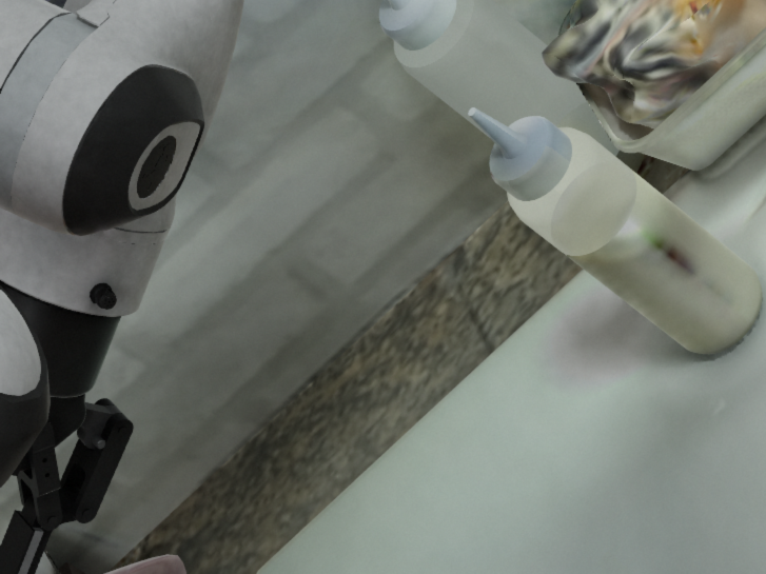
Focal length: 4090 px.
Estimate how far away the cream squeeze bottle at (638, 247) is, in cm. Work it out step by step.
Actual span ≈ 5.6 cm
Opposite edges: (607, 287), (674, 203)
Span in pixels = √((674 - 607)² + (287 - 203)²) = 107 px
Distance from the camera = focal length × actual span / span in pixels = 4090 × 5.6 / 107 = 214.1 cm
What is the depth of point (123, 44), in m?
1.884
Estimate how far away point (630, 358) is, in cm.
223.7
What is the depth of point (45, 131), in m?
1.854
